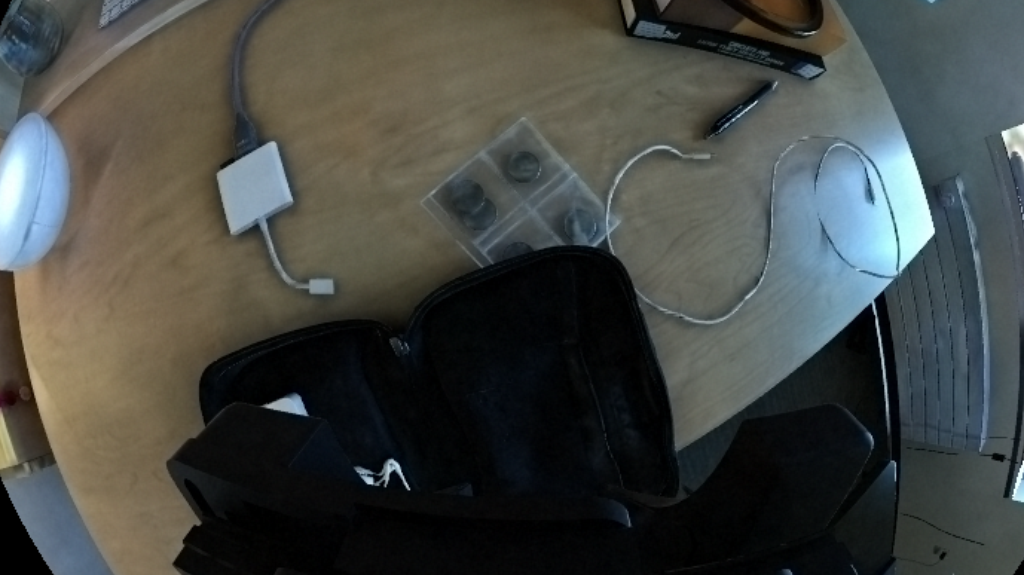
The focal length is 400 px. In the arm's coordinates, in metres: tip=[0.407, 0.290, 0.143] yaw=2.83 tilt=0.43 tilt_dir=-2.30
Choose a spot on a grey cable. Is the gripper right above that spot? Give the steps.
Grey cable: pixel (247, 141)
Going straight down, the gripper lands at: (504, 417)
Gap right in the image ≈ -0.201 m
Gap up in the image ≈ 0.190 m
Image right, in the arm's axes = (cos(yaw), sin(yaw)) = (cos(2.83), sin(2.83)) = (-0.952, 0.307)
Image up, in the arm's axes = (-sin(yaw), cos(yaw)) = (-0.307, -0.952)
Move = gap right · image right + gap up · image up = -0.201 · (-0.952, 0.307) + 0.190 · (-0.307, -0.952) = (0.133, -0.243) m
Target = tip + move = (0.407, 0.290) + (0.133, -0.243) = (0.540, 0.047) m
Length of the move = √(0.133² + (-0.243)²) = 0.277 m
Lined up (within 0.02 m)? 0.277 ≥ 0.02, so no
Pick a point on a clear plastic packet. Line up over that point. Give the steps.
Clear plastic packet: pixel (541, 213)
Going straight down, the gripper lands at: (504, 417)
Gap right in the image ≈ 0.028 m
Gap up in the image ≈ 0.139 m
Image right, in the arm's axes = (cos(yaw), sin(yaw)) = (cos(2.83), sin(2.83)) = (-0.952, 0.307)
Image up, in the arm's axes = (-sin(yaw), cos(yaw)) = (-0.307, -0.952)
Move = gap right · image right + gap up · image up = 0.028 · (-0.952, 0.307) + 0.139 · (-0.307, -0.952) = (-0.069, -0.124) m
Target = tip + move = (0.407, 0.290) + (-0.069, -0.124) = (0.338, 0.166) m
Length of the move = √((-0.069)² + (-0.124)²) = 0.142 m
Already lined up (within 0.02 m)? 0.142 ≥ 0.02, so no
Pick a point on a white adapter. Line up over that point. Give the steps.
White adapter: pixel (254, 190)
Going straight down, the gripper lands at: (504, 417)
Gap right in the image ≈ -0.186 m
Gap up in the image ≈ 0.150 m
Image right, in the arm's axes = (cos(yaw), sin(yaw)) = (cos(2.83), sin(2.83)) = (-0.952, 0.307)
Image up, in the arm's axes = (-sin(yaw), cos(yaw)) = (-0.307, -0.952)
Move = gap right · image right + gap up · image up = -0.186 · (-0.952, 0.307) + 0.150 · (-0.307, -0.952) = (0.131, -0.200) m
Target = tip + move = (0.407, 0.290) + (0.131, -0.200) = (0.538, 0.090) m
Length of the move = √(0.131² + (-0.200)²) = 0.239 m
Already lined up (within 0.02 m)? 0.239 ≥ 0.02, so no
